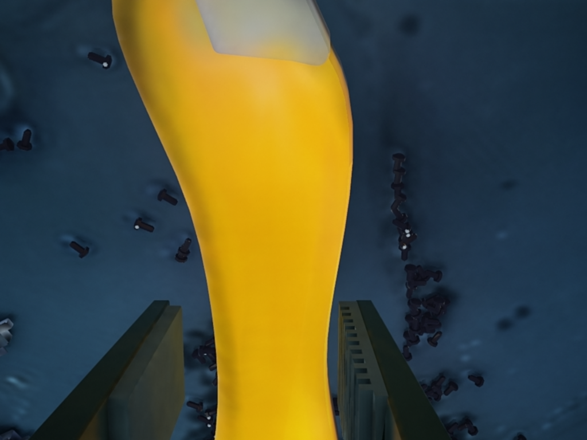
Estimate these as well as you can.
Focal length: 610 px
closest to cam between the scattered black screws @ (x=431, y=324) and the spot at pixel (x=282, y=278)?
the spot at pixel (x=282, y=278)

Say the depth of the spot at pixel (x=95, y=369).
100 mm

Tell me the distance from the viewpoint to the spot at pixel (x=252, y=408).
131 mm

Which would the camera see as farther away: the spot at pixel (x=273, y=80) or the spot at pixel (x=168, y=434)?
the spot at pixel (x=168, y=434)

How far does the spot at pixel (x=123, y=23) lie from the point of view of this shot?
92 mm

